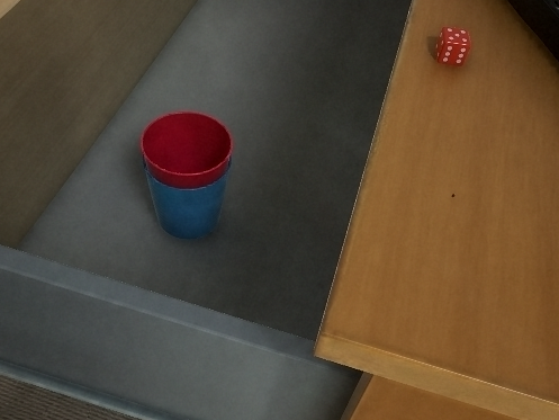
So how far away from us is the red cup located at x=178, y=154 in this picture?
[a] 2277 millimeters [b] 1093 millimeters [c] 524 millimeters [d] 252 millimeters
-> [c] 524 millimeters
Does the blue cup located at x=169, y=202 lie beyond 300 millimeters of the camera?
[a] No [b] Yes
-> [b] Yes
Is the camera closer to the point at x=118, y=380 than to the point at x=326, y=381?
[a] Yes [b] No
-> [b] No
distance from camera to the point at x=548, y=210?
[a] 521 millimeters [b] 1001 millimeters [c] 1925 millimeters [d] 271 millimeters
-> [d] 271 millimeters
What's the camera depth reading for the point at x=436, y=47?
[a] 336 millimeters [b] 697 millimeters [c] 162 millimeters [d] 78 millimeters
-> [a] 336 millimeters
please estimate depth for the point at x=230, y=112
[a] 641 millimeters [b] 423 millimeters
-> [a] 641 millimeters
